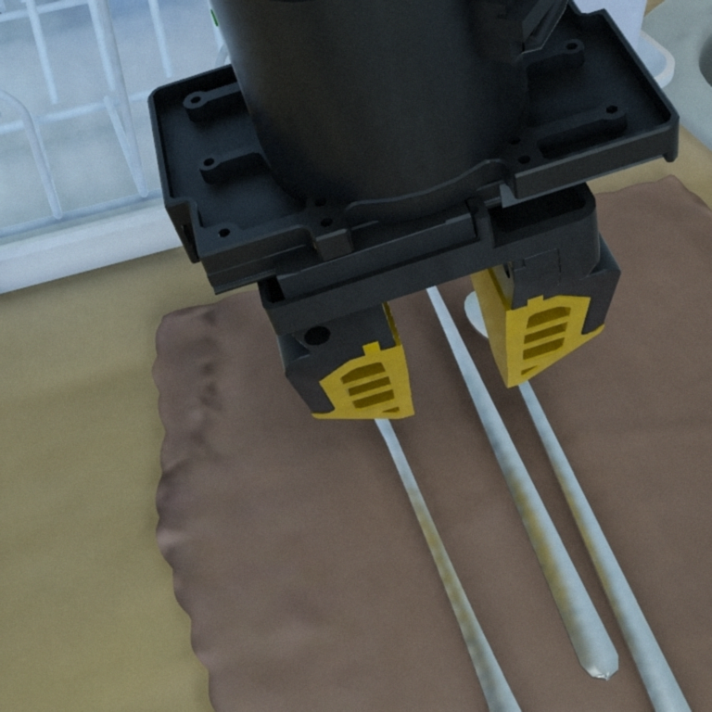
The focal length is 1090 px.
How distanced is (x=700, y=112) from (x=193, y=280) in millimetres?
218

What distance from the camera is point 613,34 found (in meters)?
0.23

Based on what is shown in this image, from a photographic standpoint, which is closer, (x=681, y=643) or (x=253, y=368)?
(x=681, y=643)

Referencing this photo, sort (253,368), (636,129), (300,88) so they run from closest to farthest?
(300,88) < (636,129) < (253,368)

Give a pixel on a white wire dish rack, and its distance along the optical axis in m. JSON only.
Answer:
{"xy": [103, 36], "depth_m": 0.440}

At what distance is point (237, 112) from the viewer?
0.801 feet

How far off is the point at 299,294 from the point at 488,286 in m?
0.06

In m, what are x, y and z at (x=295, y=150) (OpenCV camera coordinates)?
(-0.012, -0.039, 0.209)

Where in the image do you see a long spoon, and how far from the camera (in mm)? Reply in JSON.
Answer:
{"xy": [560, 576], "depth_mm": 281}

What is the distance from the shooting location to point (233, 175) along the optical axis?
9.10 inches

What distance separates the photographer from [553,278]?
0.753 feet

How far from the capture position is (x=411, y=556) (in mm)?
292

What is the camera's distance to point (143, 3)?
1.803 ft

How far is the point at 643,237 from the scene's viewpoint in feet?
1.26

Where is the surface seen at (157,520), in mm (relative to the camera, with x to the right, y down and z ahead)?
(-57, 47, 309)

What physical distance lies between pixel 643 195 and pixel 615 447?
0.13 metres

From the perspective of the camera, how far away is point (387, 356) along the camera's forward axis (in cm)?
24.6

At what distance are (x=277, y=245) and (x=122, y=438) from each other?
14.0 cm

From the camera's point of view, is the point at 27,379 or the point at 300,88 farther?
the point at 27,379
